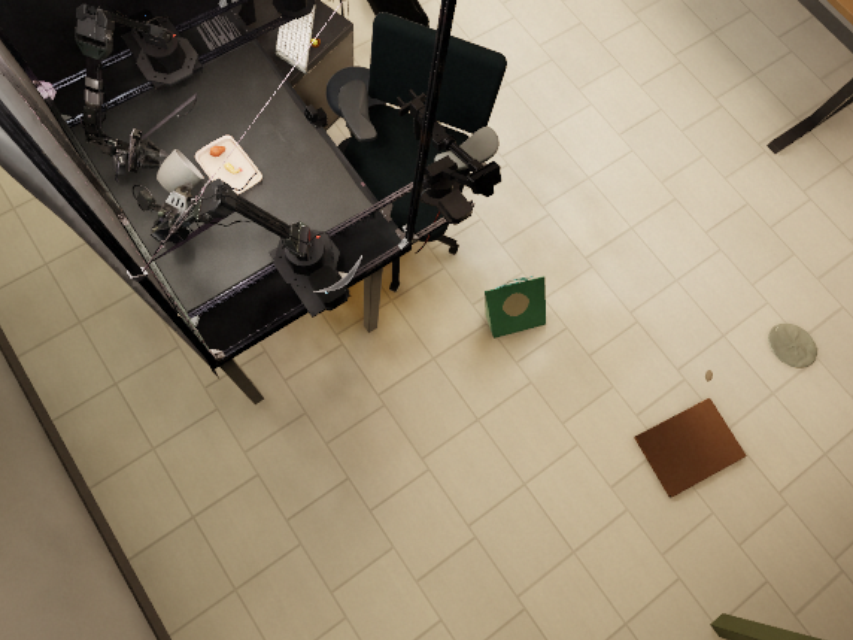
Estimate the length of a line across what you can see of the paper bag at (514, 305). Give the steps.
Actual size ≈ 27.9 cm
Endpoints: (484, 314), (545, 297)
Apparent size = √((545 - 484)² + (314 - 297)²) = 63 px
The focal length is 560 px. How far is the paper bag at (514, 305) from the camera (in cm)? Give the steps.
Depth = focal length · actual size / apparent size = 560 · 27.9 / 63 = 248.0 cm
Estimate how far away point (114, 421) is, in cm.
244.6
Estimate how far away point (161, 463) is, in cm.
241.1
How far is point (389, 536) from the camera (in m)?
2.385
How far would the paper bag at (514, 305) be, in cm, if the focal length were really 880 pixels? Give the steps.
Depth = focal length · actual size / apparent size = 880 · 27.9 / 63 = 389.7 cm
